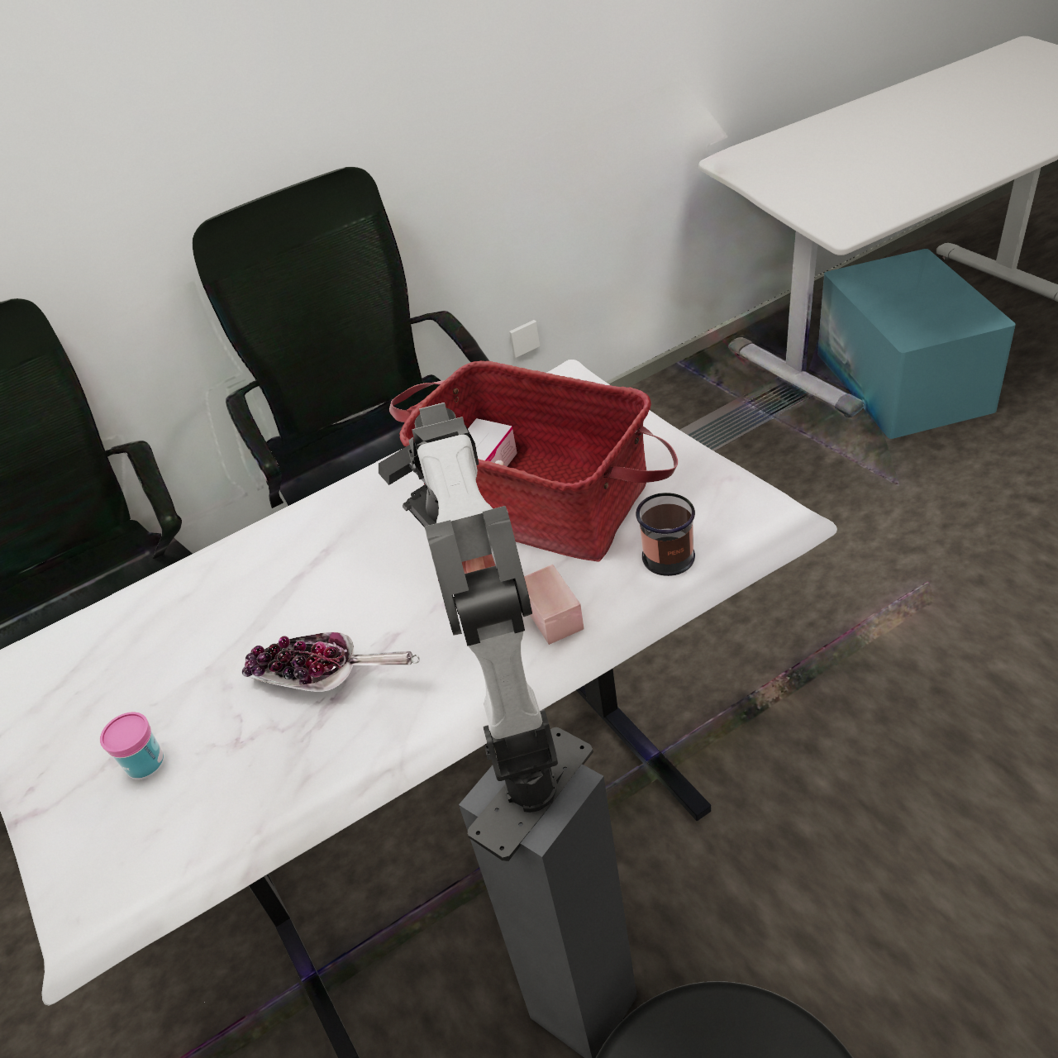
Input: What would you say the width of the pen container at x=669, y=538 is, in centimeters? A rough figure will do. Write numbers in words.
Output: eight centimetres
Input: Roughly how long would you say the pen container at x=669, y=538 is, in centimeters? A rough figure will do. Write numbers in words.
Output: thirteen centimetres
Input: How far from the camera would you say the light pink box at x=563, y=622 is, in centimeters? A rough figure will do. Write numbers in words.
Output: one hundred fifty-one centimetres
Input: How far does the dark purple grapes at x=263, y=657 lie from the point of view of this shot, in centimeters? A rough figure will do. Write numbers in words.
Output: one hundred fifty-one centimetres
